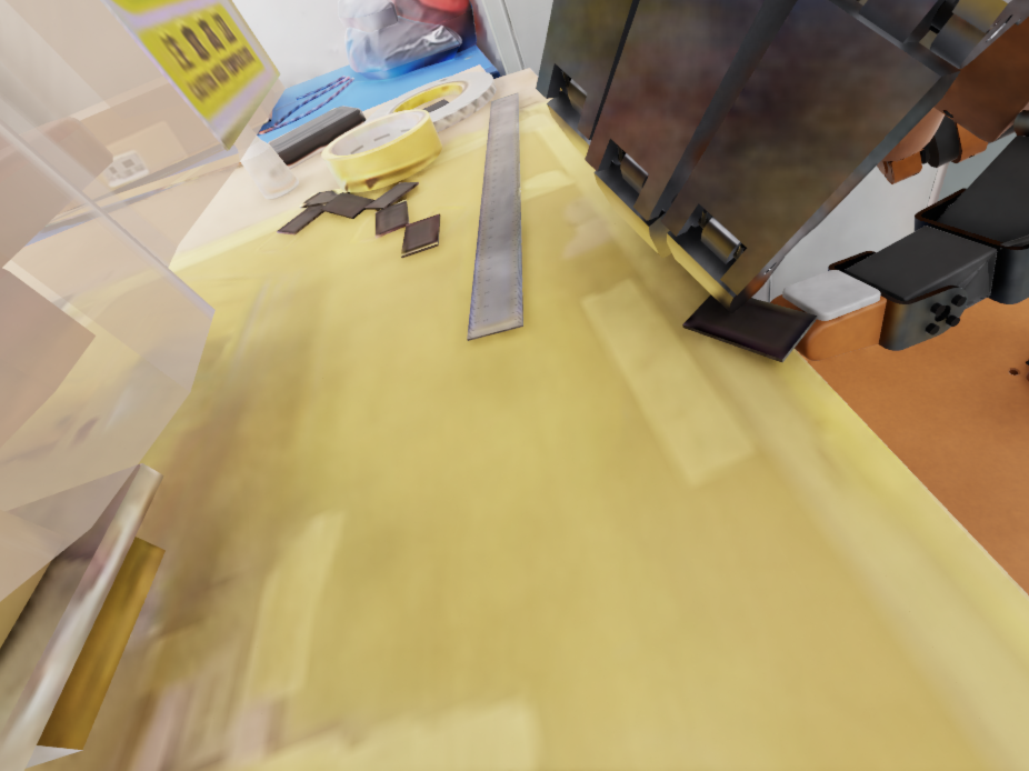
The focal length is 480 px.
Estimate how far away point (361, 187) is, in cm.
36.3
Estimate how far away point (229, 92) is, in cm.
14.9
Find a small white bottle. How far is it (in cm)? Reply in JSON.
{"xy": [269, 182], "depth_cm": 41.1}
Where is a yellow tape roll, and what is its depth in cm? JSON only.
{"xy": [402, 153], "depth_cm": 35.4}
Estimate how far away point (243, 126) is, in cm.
15.0
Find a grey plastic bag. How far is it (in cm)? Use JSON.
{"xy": [388, 57], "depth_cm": 65.7}
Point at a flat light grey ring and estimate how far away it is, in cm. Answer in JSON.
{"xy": [460, 109], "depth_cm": 42.2}
